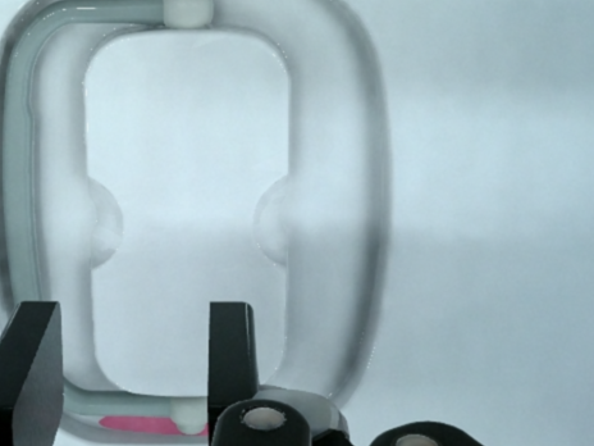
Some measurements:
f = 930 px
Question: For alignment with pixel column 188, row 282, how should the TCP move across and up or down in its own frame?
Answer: The gripper should go 0.6 cm to the right and 1.7 cm down.

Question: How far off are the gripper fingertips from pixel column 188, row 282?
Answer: About 7.4 cm straight-line.

